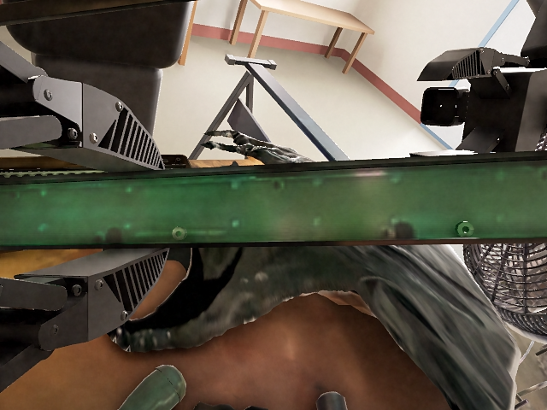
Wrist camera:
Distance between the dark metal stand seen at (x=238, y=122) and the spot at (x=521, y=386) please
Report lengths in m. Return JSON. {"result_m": 1.604}
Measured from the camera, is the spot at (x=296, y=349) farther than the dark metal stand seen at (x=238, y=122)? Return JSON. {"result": false}
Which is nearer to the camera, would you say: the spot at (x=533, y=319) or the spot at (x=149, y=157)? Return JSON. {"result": "spot at (x=149, y=157)"}
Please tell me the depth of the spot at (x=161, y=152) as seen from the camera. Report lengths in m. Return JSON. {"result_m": 1.694}
